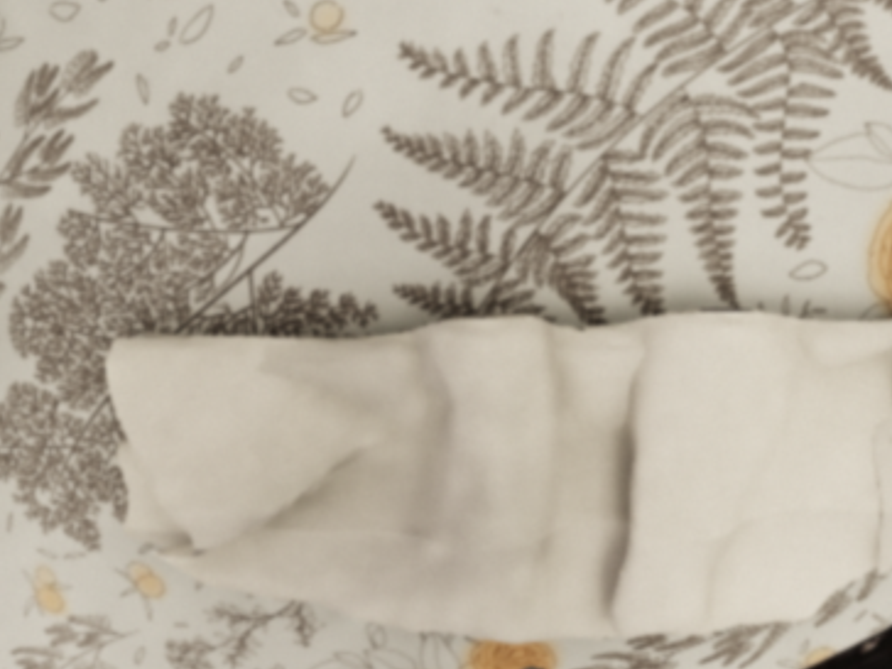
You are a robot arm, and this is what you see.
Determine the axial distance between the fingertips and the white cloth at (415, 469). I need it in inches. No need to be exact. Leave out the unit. 2
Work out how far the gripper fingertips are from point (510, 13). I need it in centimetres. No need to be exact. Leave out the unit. 13
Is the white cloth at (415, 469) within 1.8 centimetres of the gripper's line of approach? no
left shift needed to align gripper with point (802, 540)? no
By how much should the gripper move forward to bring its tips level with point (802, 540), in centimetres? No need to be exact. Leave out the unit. 5
